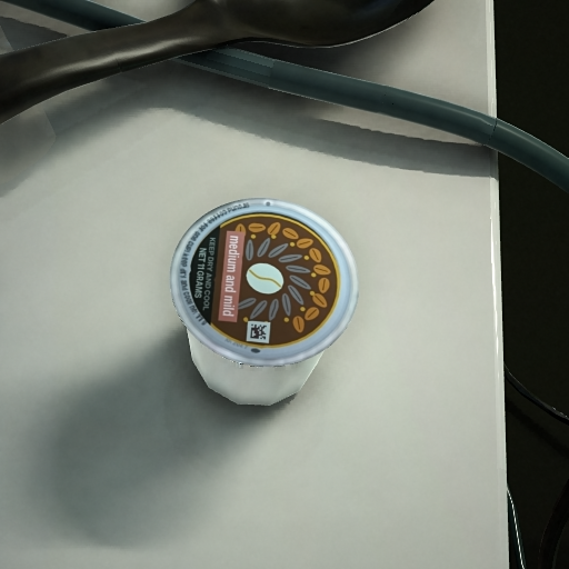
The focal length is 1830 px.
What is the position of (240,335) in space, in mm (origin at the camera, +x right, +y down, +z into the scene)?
(-11, 13, 476)

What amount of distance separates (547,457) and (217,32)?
944 millimetres

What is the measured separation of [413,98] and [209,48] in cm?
6.3

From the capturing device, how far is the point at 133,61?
538 mm

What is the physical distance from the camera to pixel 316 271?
486 millimetres

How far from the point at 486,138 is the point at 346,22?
0.06 metres

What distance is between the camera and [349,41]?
1.802ft

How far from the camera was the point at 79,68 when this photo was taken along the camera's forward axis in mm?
528

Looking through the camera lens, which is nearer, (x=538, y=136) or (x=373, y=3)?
(x=373, y=3)

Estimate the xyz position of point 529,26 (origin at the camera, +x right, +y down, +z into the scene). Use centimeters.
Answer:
(21.8, -23.0, 162.6)

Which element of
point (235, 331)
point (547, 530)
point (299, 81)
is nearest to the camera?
point (235, 331)

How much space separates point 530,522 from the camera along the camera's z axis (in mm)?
1416

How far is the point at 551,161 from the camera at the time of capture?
556 millimetres

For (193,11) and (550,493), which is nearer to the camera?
(193,11)

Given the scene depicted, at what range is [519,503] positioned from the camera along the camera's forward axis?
1423 millimetres

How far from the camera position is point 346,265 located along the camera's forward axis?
488 mm

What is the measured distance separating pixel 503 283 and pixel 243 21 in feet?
3.19
